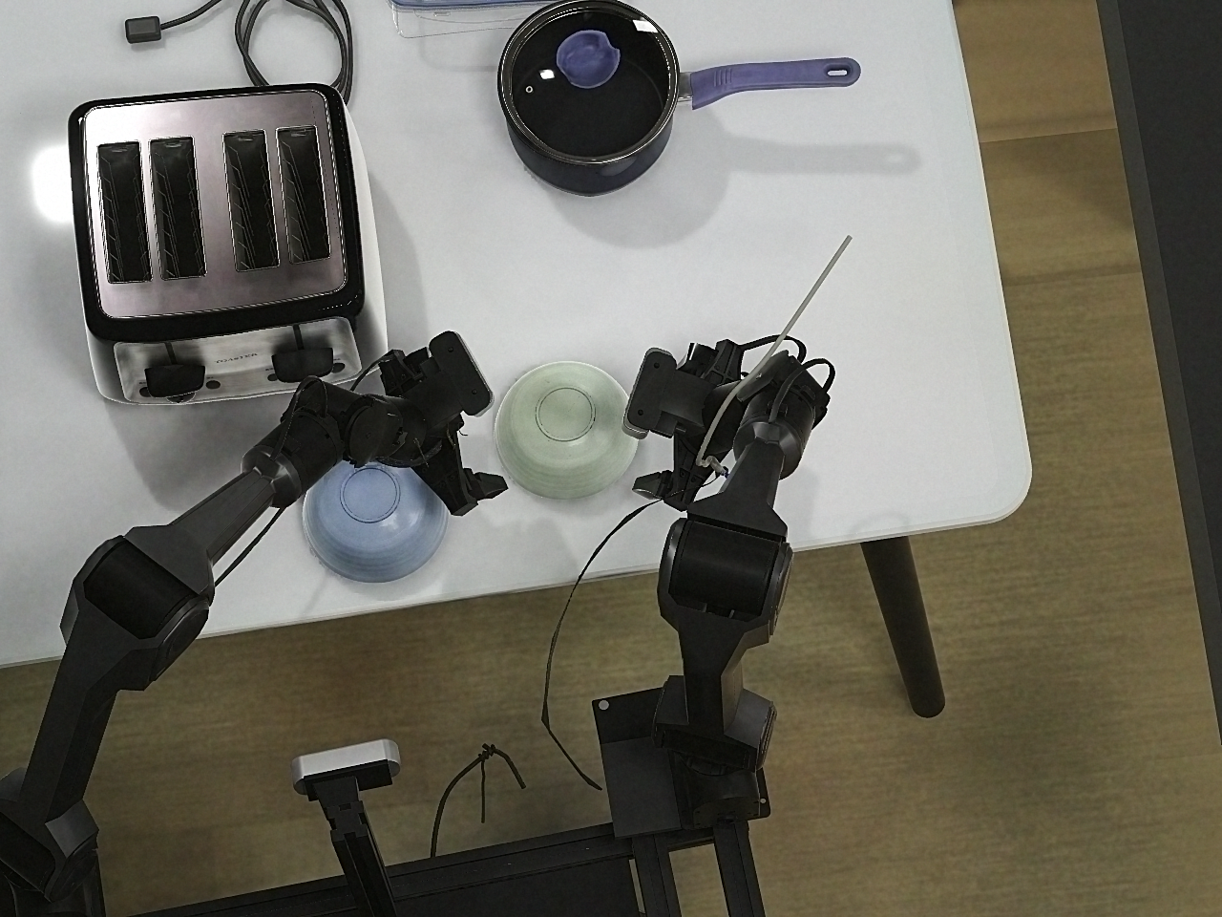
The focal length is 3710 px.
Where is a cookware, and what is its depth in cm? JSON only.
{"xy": [564, 82], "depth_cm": 337.2}
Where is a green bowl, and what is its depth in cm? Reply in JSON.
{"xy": [559, 441], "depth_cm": 330.8}
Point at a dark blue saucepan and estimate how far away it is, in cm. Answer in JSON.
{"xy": [705, 80], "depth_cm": 339.3}
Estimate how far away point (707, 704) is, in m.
3.010
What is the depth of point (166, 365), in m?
3.306
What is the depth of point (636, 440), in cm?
335.6
